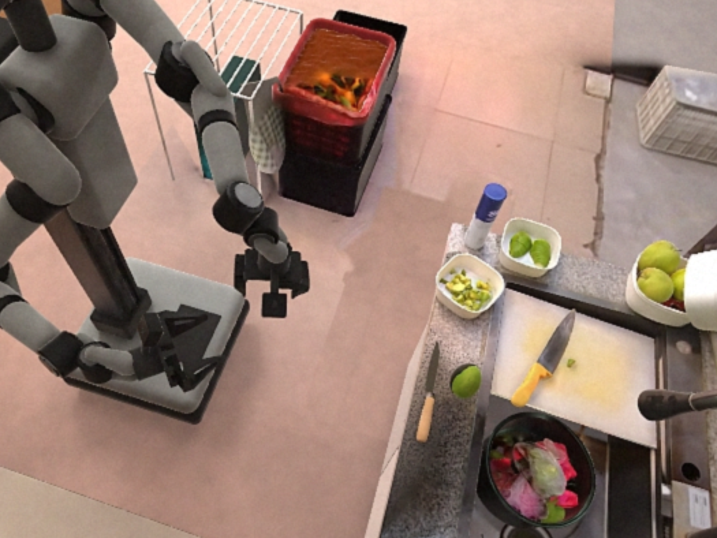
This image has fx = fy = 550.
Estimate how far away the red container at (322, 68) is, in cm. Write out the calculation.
Physical size: about 36.7 cm
Edges: (288, 58), (380, 85)
Size in pixels = sqrt((380 - 288)^2 + (85 - 58)^2) = 96 px
Depth = focal length * physical size / size in pixels = 550 * 36.7 / 96 = 210.3 cm
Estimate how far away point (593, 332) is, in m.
1.240
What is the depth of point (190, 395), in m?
1.716
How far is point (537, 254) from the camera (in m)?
1.279
